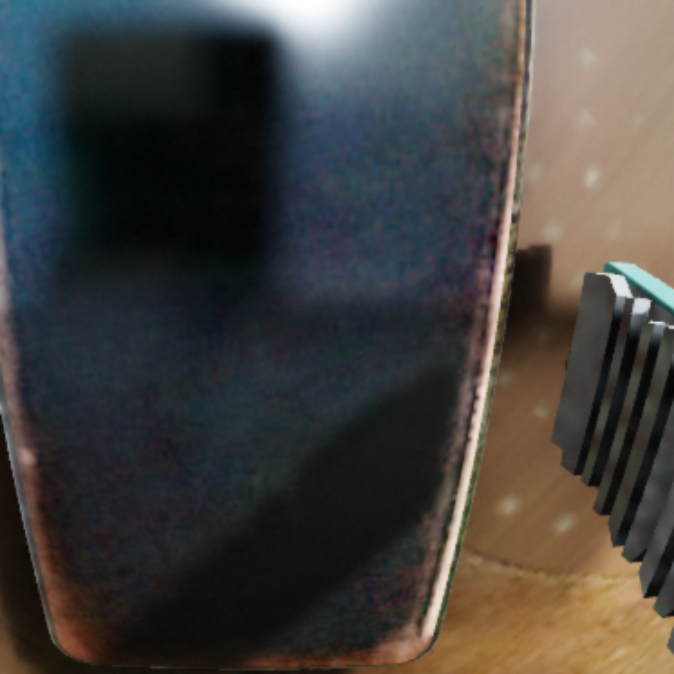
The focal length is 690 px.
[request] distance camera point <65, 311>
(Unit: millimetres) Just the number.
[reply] 87
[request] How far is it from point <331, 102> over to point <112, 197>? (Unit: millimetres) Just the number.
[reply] 29
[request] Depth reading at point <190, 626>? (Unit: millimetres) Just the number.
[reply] 112
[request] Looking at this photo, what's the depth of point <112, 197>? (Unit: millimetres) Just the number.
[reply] 82
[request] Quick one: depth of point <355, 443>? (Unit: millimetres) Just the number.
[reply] 100
